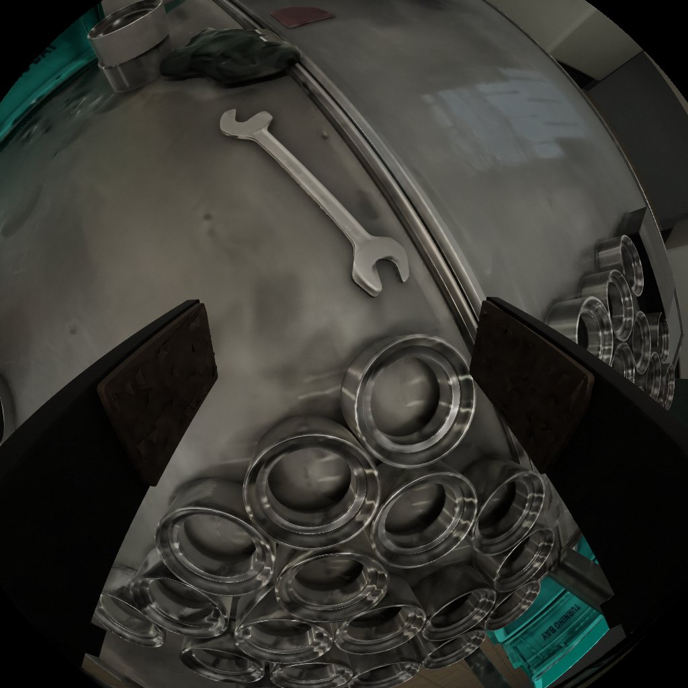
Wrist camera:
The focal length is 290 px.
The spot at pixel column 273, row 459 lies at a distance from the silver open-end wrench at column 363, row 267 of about 12.4 cm.
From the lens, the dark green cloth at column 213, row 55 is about 13.7 cm away.
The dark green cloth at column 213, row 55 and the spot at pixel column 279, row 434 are 29.8 cm apart.
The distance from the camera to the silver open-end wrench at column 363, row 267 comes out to 17.7 cm.
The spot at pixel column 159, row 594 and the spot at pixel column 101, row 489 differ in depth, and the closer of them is the spot at pixel column 101, row 489.
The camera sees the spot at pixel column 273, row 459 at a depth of 14.0 cm.
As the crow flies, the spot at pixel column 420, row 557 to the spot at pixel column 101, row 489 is 19.1 cm.
